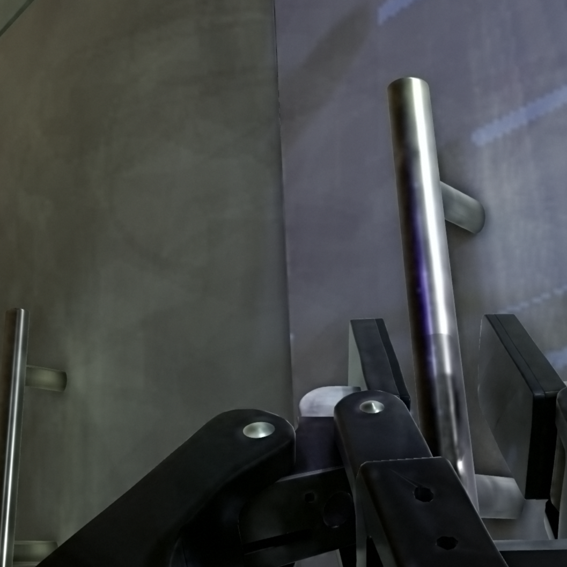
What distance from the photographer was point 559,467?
13.0cm

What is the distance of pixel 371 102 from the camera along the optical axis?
0.847 ft

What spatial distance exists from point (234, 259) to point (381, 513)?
0.703 feet

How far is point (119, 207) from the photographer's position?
0.377 metres

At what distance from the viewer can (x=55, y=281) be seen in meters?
0.411

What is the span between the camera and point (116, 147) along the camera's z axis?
39.2cm

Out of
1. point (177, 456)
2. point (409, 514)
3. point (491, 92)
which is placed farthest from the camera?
point (491, 92)

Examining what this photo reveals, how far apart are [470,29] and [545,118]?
4.3 centimetres

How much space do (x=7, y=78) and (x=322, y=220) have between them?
344mm

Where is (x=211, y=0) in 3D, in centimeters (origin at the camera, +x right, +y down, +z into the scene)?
(-3.2, -12.7, 35.4)

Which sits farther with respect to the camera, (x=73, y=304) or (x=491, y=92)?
(x=73, y=304)

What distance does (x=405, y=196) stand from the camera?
191mm

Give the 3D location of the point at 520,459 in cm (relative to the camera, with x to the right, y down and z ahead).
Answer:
(4.3, 3.2, 14.3)

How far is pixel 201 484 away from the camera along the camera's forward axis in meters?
0.106

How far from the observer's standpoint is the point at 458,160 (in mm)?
226

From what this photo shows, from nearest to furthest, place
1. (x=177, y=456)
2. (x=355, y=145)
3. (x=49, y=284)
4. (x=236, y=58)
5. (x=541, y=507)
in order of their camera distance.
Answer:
(x=177, y=456) → (x=541, y=507) → (x=355, y=145) → (x=236, y=58) → (x=49, y=284)

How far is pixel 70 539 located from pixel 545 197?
0.495 feet

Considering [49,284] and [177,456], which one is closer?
[177,456]

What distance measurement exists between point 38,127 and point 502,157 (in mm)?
330

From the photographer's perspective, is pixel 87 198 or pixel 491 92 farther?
pixel 87 198

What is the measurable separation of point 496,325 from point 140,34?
0.971 ft

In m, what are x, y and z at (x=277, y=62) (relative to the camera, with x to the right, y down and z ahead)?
(-0.002, -0.085, 0.302)

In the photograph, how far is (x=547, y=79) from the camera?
209mm
